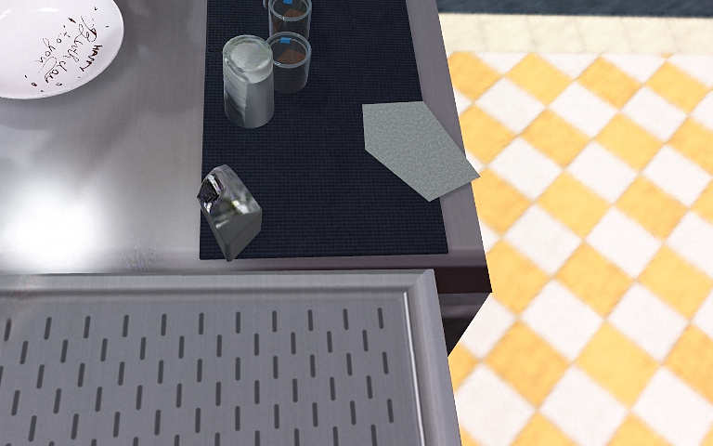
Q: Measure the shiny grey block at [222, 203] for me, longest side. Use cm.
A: 14
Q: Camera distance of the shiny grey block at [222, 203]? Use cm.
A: 112
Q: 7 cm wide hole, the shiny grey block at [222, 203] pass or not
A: no
